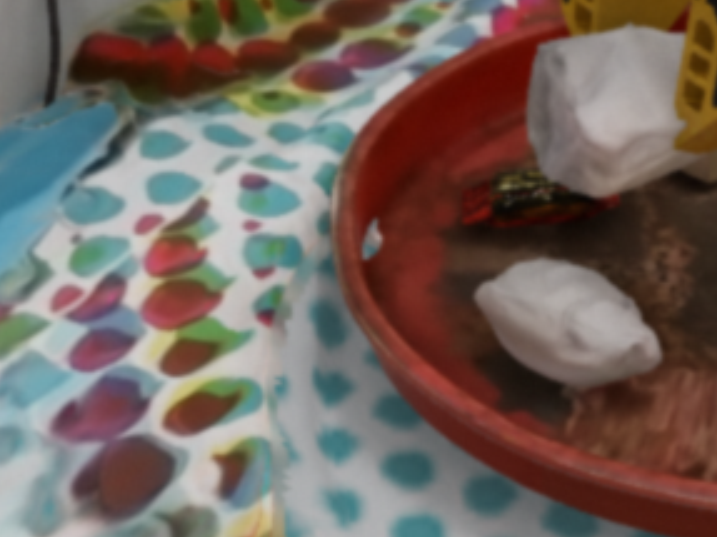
* **straight-line distance the surface at x=650, y=400 to the surface at x=193, y=480:** 177 mm
* **farther one between the surface at x=188, y=16 and the surface at x=650, y=400:** the surface at x=188, y=16
* **direct distance the surface at x=665, y=258–the surface at x=188, y=16:** 273 mm
* **depth reading for the surface at x=665, y=258:** 695 mm
* **nearer the camera, the surface at x=653, y=93 or the surface at x=96, y=36:** the surface at x=653, y=93
* **the surface at x=148, y=133 camera depth:** 740 mm
* **distance between the surface at x=96, y=36 and the surface at x=653, y=93:** 319 mm
